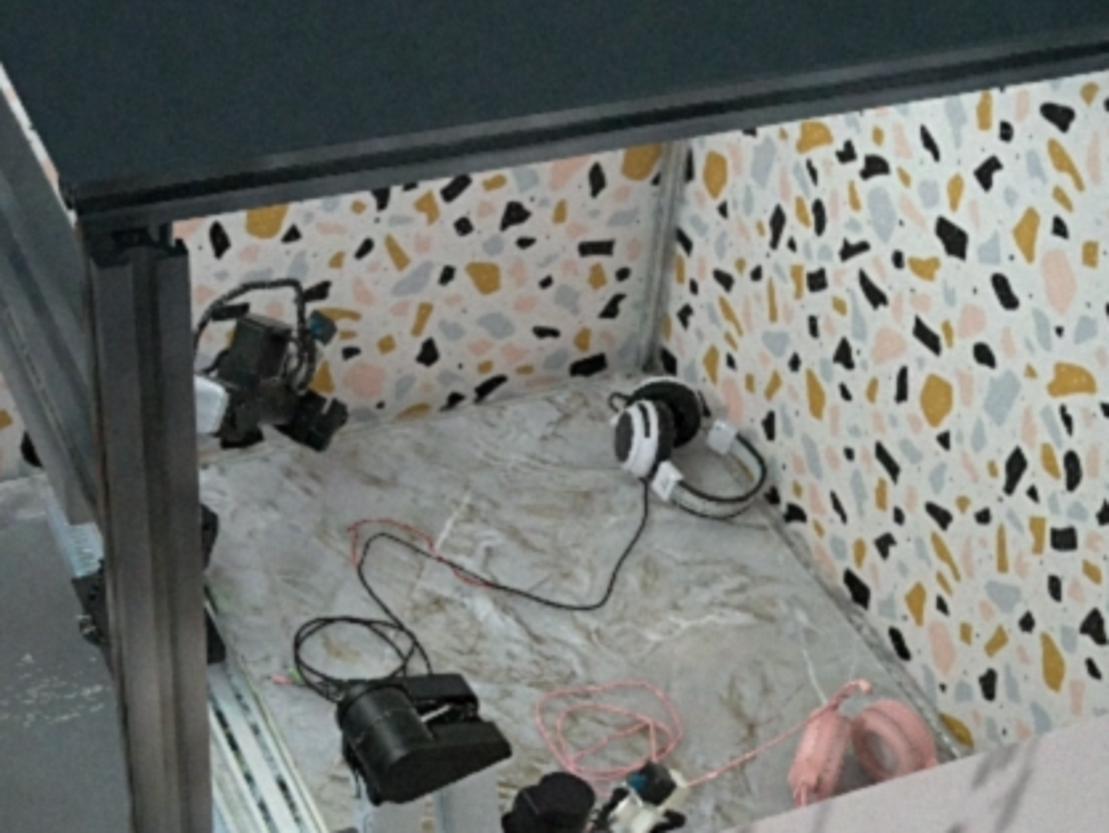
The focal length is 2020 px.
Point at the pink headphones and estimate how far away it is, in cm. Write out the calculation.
Position in the image: (895, 738)
Edges: (793, 764), (925, 724)
Size in the image = √((925 − 793)² + (764 − 724)²) = 138 px
Physical size ≈ 15.3 cm
Depth = focal length × physical size ÷ size in the image = 2020 × 15.3 ÷ 138 = 224.0 cm
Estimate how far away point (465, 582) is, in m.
2.429
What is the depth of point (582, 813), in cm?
187.2
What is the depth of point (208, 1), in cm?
95.6
